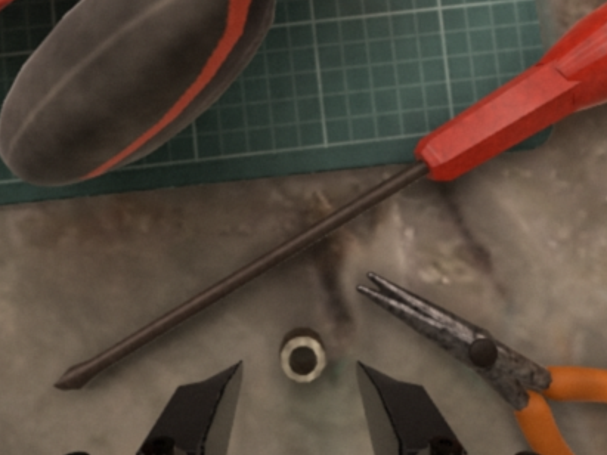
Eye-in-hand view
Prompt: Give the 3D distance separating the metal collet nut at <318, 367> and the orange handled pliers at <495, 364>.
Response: 0.066 meters.

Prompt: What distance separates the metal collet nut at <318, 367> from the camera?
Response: 0.153 meters.

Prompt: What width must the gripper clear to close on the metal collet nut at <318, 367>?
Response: 0.017 meters.

